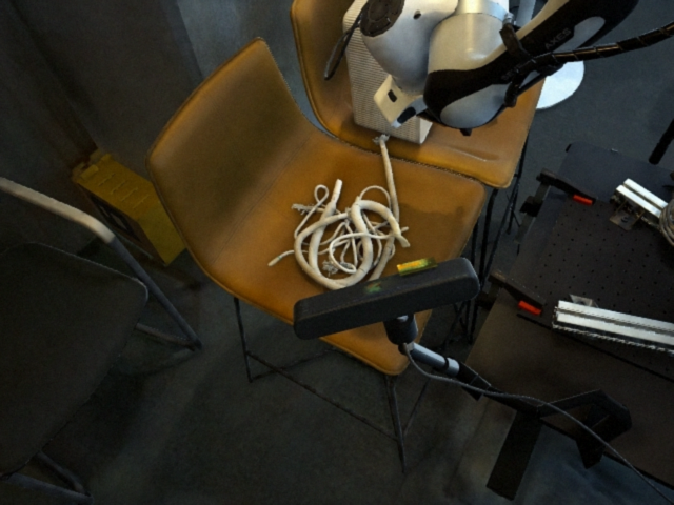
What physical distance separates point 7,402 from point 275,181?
0.774m

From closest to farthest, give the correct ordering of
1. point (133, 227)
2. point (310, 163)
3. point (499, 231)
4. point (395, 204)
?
point (395, 204)
point (310, 163)
point (499, 231)
point (133, 227)

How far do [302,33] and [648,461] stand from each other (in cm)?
94.6

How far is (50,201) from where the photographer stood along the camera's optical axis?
4.054 ft

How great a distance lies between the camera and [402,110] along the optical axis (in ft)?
2.556

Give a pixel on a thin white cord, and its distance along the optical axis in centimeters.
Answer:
[403,242], 101.6 centimeters

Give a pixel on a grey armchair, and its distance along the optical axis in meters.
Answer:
(42,303), 1.325 meters

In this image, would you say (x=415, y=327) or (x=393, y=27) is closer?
(x=415, y=327)

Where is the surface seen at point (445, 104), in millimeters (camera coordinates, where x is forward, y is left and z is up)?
(626, -128, 174)

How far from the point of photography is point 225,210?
103.4 centimetres

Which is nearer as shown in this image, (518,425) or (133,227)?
(518,425)

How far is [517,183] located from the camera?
1628 mm

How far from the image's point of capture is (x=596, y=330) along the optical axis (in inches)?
33.73

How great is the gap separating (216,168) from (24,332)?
706 mm

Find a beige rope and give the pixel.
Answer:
[334, 285]

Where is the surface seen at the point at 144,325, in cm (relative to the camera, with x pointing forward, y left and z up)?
(176.5, 63.6, -24.2)

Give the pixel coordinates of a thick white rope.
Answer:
(380, 209)

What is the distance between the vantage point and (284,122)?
1108 millimetres

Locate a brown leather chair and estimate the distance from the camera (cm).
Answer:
(240,159), 103.6 cm

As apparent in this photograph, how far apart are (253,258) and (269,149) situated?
0.762 ft

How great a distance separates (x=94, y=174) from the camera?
5.860 ft

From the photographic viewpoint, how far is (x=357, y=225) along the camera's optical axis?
1.041 metres
